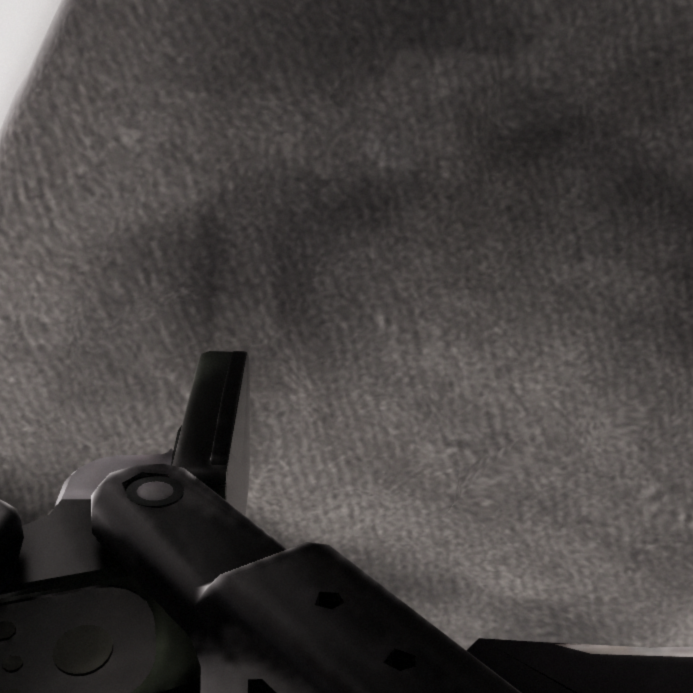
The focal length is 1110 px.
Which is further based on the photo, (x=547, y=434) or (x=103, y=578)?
(x=547, y=434)

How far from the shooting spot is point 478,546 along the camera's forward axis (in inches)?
7.90

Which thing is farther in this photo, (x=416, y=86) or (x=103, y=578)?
(x=416, y=86)

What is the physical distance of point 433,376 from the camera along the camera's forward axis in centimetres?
18.5

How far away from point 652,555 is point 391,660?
127 mm

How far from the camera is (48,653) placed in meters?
0.109

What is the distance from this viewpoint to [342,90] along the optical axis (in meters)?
0.163

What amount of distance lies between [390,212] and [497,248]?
1.8 cm

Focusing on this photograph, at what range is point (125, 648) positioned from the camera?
0.112 m

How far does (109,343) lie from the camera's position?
0.179 m

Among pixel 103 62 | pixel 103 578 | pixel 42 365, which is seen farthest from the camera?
pixel 42 365

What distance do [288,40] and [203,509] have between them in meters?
0.079

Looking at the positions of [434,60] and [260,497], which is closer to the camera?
[434,60]

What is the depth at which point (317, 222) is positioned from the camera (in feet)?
0.564

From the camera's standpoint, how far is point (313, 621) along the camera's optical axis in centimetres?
8.7

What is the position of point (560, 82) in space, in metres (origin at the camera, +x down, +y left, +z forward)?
(-0.039, -0.032, 0.166)

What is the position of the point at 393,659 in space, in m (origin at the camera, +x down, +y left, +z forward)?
(0.024, -0.004, 0.085)

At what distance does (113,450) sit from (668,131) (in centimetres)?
10.3

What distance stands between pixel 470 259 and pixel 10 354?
7.6 centimetres

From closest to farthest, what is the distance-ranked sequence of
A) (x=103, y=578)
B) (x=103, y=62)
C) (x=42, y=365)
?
1. (x=103, y=578)
2. (x=103, y=62)
3. (x=42, y=365)

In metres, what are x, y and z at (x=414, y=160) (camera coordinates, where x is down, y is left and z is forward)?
(-0.028, -0.010, 0.169)

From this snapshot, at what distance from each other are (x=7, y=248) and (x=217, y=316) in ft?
0.112

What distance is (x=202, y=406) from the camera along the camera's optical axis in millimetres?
136
